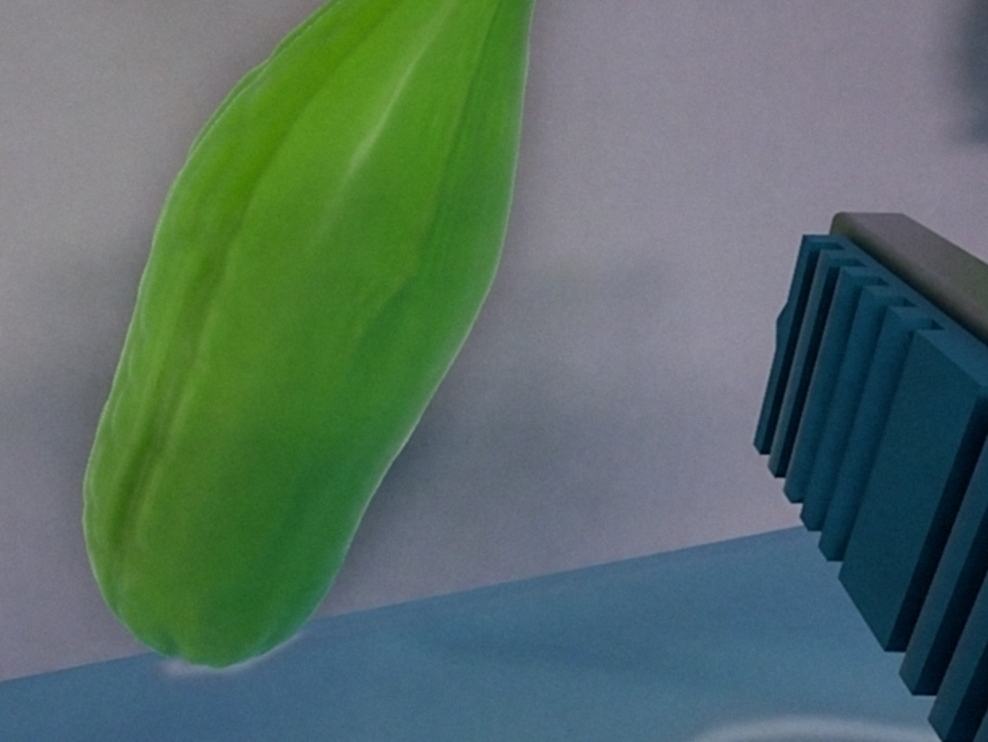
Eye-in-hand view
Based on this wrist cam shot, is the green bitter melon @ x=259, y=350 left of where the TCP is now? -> Yes
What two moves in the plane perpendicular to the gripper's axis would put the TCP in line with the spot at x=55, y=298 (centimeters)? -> Left: 6.1 centimeters; down: 3.1 centimeters
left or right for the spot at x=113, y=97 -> Left
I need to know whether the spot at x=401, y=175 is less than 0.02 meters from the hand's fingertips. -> No
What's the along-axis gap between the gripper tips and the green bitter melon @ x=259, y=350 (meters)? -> 0.037 meters
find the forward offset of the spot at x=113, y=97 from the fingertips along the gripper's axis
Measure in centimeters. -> 8.7 centimeters
